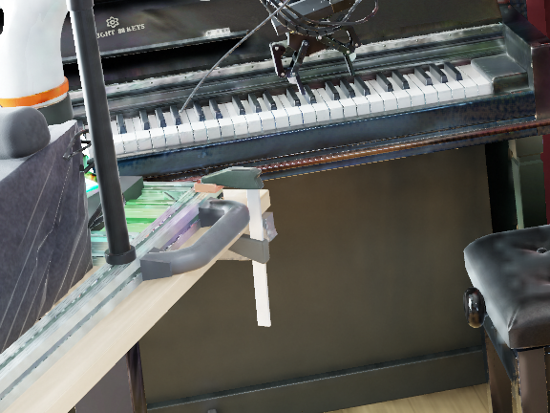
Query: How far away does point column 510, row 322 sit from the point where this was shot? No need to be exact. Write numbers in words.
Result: nine feet
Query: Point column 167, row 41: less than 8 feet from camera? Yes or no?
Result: no
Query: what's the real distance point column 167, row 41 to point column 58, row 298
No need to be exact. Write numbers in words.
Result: three feet
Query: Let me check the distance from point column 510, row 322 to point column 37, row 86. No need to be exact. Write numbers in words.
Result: three feet
